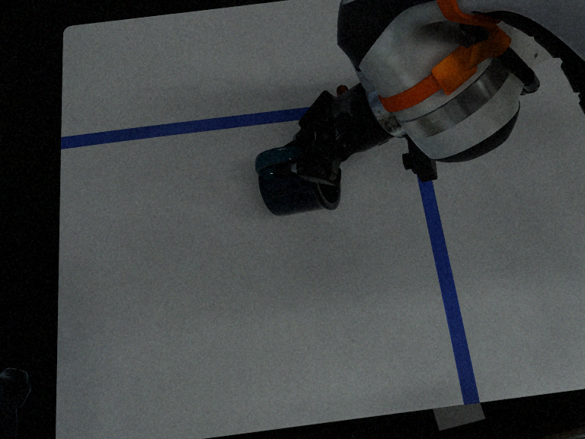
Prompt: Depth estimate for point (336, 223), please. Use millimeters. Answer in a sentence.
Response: I'd say 788 mm.

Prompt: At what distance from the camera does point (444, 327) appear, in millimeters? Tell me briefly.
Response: Around 734 mm.

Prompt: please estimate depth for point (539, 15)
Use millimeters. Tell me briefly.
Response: Depth: 252 mm.

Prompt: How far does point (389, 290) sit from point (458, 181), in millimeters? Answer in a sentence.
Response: My estimate is 225 mm.

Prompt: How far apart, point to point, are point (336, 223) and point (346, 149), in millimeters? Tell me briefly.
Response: Best guess: 234 mm.

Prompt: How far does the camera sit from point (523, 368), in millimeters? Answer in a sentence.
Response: It's about 713 mm away.

